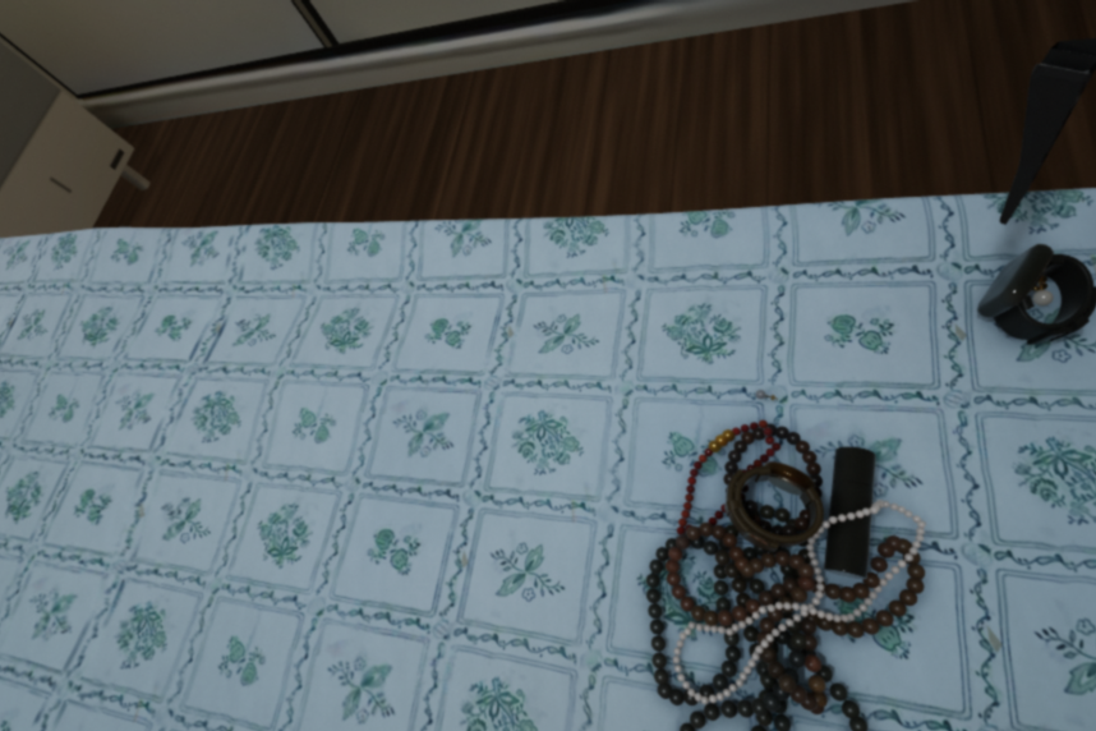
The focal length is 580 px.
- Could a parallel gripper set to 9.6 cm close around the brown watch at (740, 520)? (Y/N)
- Y
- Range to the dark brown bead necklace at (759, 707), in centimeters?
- 29.9 cm
